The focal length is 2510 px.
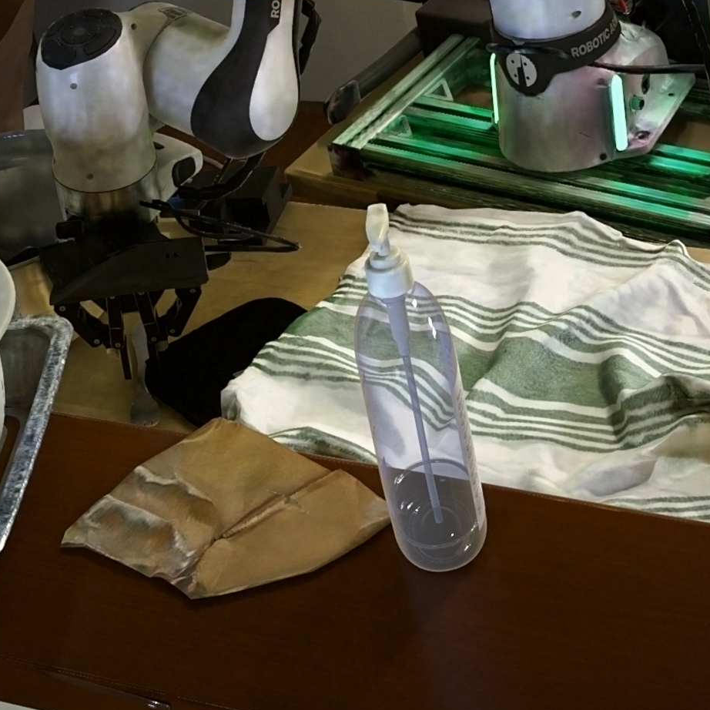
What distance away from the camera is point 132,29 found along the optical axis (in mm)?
2073

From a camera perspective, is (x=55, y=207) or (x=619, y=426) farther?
(x=55, y=207)

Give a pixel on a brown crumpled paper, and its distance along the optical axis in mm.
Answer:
(222, 507), 1836 mm

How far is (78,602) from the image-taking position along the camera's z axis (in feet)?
5.849

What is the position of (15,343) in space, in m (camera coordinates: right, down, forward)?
(-0.269, -0.009, 1.991)

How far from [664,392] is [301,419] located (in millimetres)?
316

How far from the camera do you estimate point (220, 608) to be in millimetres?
1748

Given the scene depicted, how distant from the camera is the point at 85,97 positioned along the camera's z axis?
2.038 meters

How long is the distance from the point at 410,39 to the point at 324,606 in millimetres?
1186

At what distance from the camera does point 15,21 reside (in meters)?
3.994

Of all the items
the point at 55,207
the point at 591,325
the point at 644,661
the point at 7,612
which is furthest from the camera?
the point at 55,207

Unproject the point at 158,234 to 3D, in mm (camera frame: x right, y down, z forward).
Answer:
(-165, -101, 2114)

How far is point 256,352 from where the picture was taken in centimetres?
226.4

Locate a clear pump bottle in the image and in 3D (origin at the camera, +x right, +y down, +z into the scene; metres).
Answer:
(408, 386), at (0.035, 0.020, 1.637)

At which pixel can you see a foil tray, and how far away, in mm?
[32,370], 1993 mm

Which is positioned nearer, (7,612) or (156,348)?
(7,612)

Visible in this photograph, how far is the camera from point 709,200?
2409 millimetres

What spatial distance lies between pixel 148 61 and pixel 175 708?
2.091 feet

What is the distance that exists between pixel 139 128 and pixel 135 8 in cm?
11.4

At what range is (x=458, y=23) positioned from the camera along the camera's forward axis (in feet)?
9.038
